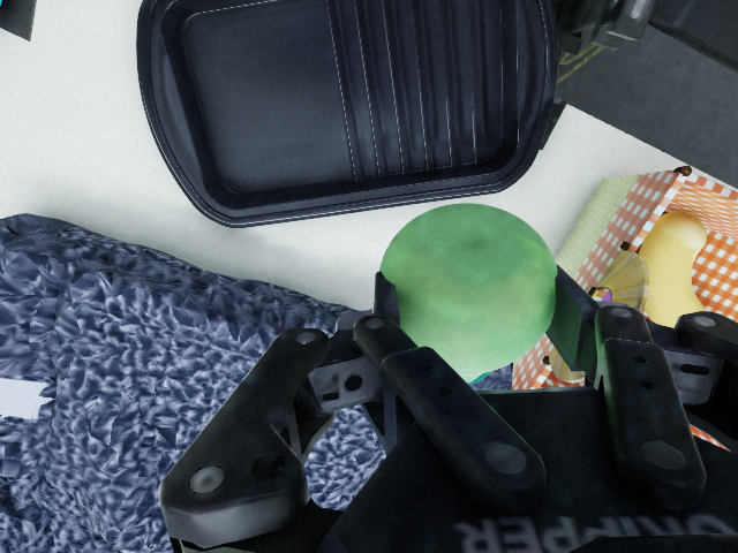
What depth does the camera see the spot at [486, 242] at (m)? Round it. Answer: about 0.15 metres
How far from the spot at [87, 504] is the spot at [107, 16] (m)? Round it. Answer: about 0.34 metres
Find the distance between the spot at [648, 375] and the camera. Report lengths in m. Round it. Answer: about 0.09 metres
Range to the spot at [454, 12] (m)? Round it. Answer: about 0.29 metres
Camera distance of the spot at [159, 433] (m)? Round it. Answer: about 0.34 metres
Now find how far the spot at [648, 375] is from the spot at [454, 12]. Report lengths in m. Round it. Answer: about 0.28 metres
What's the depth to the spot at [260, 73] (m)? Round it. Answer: about 0.31 metres
